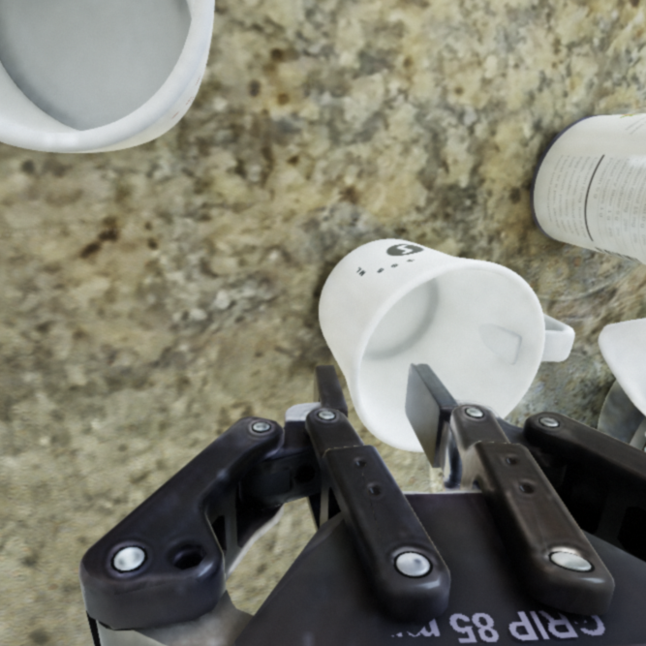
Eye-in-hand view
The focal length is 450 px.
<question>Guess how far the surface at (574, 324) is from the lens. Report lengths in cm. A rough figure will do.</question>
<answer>34cm</answer>
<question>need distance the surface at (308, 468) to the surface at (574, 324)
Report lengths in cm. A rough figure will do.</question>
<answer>29cm</answer>
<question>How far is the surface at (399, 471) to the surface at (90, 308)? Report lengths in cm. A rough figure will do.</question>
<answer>24cm</answer>
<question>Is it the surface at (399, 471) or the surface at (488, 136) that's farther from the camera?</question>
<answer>The surface at (399, 471)</answer>
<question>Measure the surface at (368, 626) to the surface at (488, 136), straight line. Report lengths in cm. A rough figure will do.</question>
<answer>26cm</answer>
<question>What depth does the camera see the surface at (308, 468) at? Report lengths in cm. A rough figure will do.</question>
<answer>12cm</answer>
